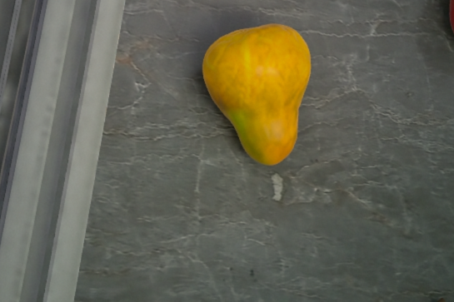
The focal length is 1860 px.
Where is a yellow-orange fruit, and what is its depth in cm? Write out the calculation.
Position in the image: (257, 100)
Edges: (233, 31), (297, 130)
Apparent span = √((297 - 233)² + (130 - 31)²) = 118 px
True span ≈ 7.2 cm
Distance from the camera = focal length · true span / apparent span = 1860 · 7.2 / 118 = 113.5 cm
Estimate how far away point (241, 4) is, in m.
1.196
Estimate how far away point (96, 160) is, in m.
0.680
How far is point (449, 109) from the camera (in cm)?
121.0
